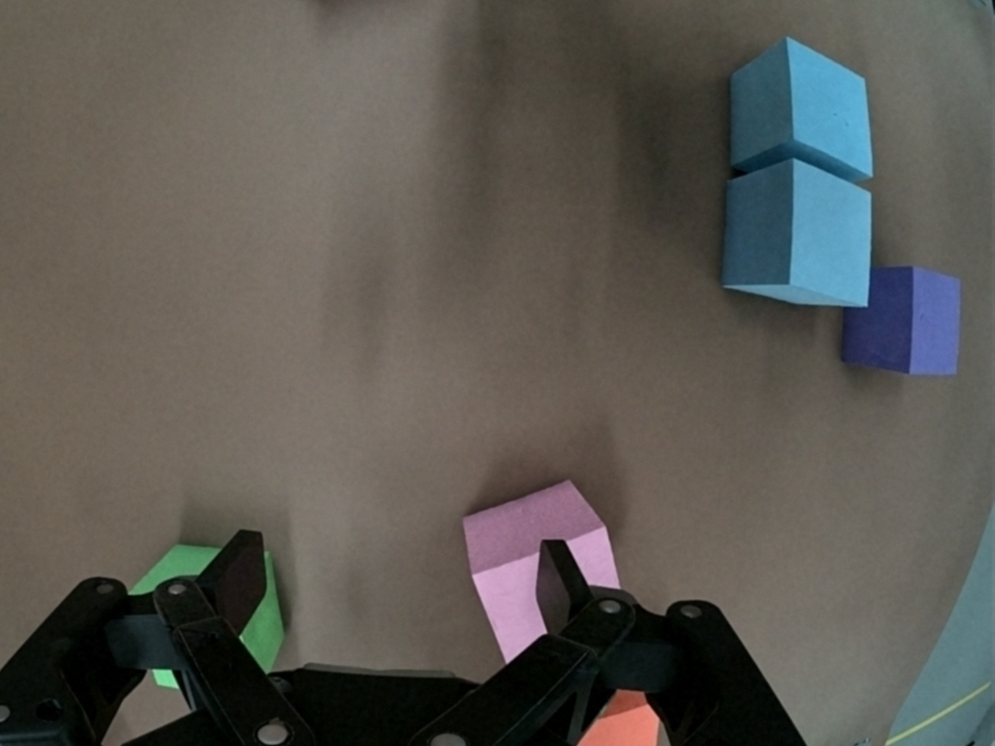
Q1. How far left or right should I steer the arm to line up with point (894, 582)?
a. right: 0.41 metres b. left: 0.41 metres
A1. a

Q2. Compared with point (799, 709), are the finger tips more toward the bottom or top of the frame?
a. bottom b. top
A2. b

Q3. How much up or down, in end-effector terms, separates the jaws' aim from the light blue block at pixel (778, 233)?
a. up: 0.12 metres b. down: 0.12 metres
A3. a

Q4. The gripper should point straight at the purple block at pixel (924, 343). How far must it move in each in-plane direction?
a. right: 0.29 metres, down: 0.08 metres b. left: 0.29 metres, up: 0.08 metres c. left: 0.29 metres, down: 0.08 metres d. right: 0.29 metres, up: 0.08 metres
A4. d

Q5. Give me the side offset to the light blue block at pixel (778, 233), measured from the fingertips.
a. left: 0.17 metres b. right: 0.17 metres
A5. b

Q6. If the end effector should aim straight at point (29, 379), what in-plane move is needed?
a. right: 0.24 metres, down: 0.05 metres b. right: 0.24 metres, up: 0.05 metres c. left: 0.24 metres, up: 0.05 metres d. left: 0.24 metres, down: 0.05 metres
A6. c

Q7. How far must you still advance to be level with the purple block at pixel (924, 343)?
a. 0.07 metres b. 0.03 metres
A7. b

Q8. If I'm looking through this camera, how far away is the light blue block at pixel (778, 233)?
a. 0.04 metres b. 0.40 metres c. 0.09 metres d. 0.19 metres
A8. d

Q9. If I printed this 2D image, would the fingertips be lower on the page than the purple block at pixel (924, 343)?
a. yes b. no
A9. a

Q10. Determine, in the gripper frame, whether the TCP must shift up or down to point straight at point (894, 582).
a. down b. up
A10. a

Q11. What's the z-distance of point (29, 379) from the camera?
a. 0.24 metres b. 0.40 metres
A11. a

